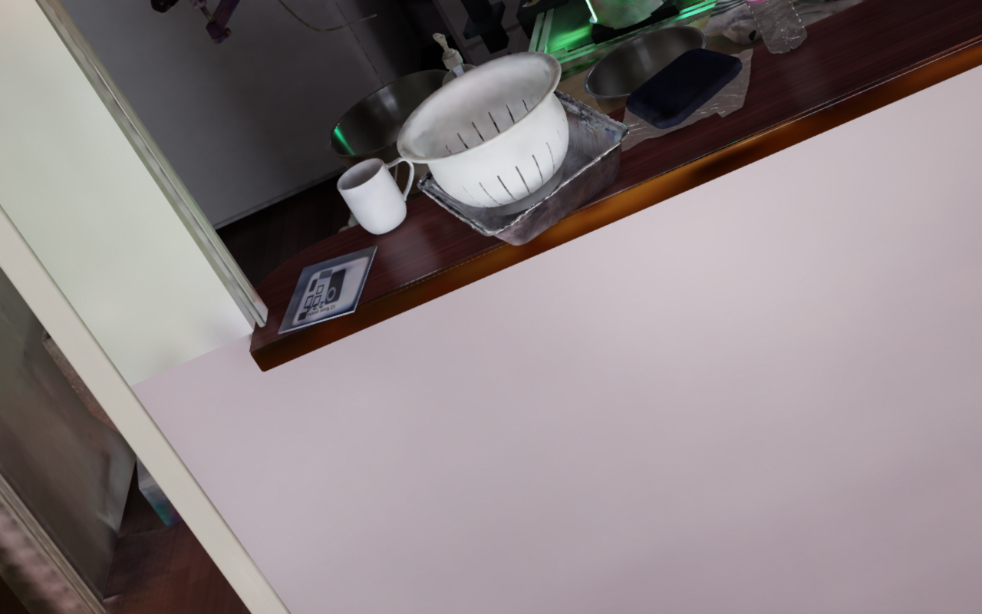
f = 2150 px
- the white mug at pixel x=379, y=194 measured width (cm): 12
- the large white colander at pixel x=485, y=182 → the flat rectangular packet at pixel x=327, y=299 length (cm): 33
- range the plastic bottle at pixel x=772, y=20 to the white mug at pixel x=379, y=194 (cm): 66
